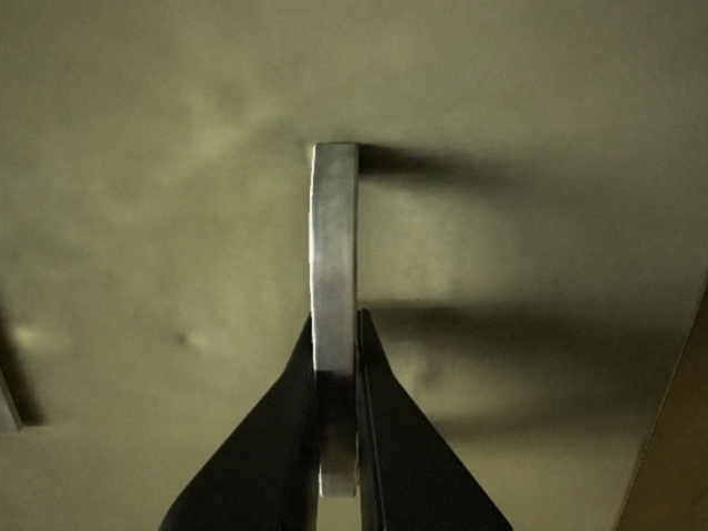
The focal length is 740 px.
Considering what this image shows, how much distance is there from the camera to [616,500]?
239 millimetres

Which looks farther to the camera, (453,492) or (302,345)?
(302,345)

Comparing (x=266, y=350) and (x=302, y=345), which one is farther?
(x=266, y=350)

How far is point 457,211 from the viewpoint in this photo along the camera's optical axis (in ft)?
0.56

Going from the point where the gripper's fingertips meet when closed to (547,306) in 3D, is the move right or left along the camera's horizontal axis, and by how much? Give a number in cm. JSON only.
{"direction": "right", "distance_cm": 5.2}

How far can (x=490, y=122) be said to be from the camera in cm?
15.8

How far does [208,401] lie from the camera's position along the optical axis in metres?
0.21

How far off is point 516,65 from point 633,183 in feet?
0.13

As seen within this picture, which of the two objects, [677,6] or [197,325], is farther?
[197,325]

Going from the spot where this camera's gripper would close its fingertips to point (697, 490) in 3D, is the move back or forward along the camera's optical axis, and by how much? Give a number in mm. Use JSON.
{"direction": "forward", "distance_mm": 114}

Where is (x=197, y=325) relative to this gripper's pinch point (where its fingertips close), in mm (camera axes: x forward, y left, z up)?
(7, 38, 0)

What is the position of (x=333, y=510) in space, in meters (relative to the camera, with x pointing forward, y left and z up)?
(0.242, 0.007, -0.080)

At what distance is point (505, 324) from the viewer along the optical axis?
0.19 meters

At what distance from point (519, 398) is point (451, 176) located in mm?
77

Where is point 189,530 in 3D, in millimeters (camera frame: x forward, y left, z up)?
(120, 27, -43)

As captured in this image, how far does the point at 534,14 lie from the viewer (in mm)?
144

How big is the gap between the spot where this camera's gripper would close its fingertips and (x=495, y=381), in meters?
0.05

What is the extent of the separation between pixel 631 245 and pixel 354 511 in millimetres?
126

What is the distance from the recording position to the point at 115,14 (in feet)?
0.47

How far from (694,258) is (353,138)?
3.51 inches

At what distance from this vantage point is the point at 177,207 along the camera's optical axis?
0.17m

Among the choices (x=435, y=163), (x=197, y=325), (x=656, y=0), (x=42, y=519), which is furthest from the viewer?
(x=42, y=519)

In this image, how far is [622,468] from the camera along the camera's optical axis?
0.23m

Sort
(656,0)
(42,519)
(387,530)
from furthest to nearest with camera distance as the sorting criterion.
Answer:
1. (42,519)
2. (656,0)
3. (387,530)

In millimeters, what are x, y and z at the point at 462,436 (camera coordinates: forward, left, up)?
(220, -32, -51)

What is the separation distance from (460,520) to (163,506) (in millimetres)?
147

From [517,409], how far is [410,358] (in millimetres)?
38
